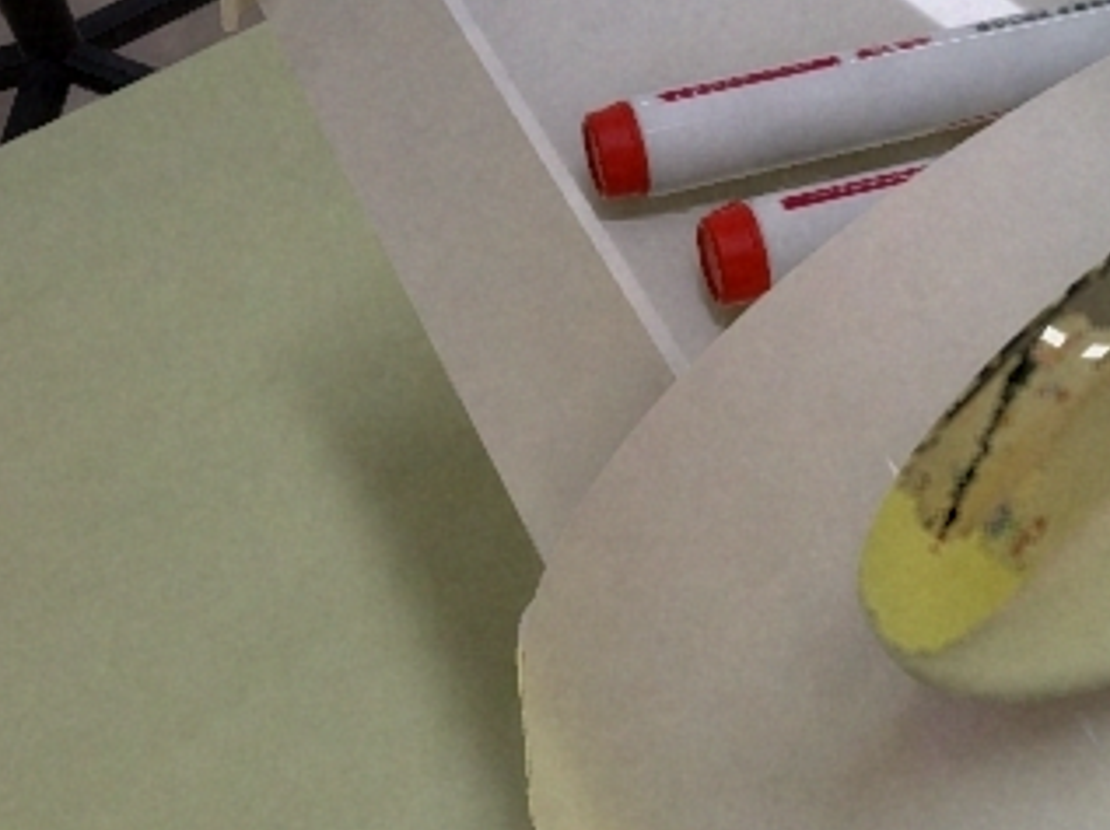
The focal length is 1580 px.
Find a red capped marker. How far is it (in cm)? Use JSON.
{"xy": [961, 57], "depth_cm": 24.6}
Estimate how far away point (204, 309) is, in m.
0.44
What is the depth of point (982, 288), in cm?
15.7
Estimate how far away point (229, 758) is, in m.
0.36
